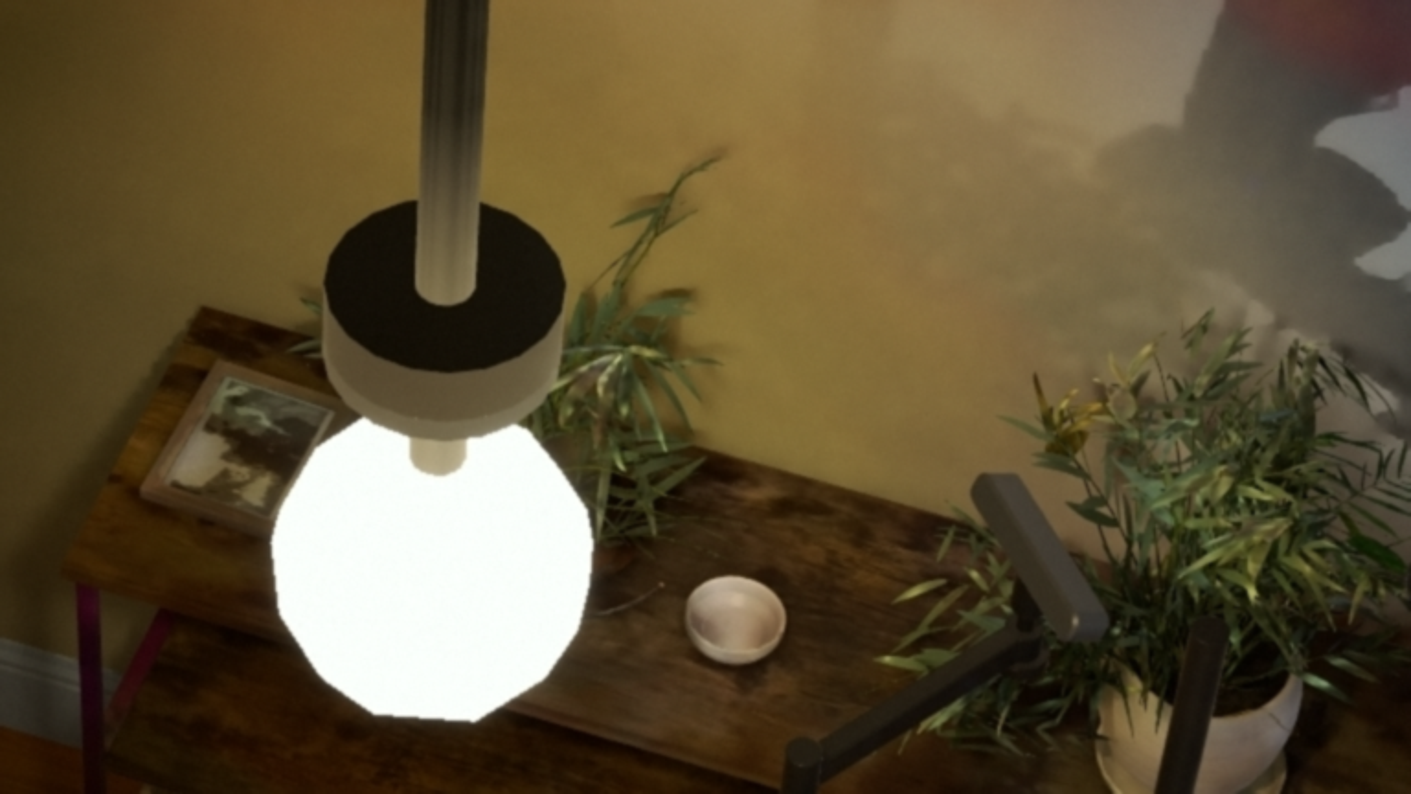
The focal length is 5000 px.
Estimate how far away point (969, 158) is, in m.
4.381
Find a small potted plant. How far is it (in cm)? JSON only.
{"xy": [590, 451], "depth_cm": 458.4}
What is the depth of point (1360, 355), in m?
4.403
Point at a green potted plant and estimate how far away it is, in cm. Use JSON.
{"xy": [1145, 657], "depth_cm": 430.1}
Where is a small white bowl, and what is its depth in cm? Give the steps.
Location: (724, 614)
Endpoints: (685, 620), (785, 620)
Size in the image = 785 - 685 = 100 px
Real size ≈ 9.2 cm
Depth = focal length * real size / size in the image = 5000 * 9.2 / 100 = 460.0 cm
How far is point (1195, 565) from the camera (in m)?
4.159
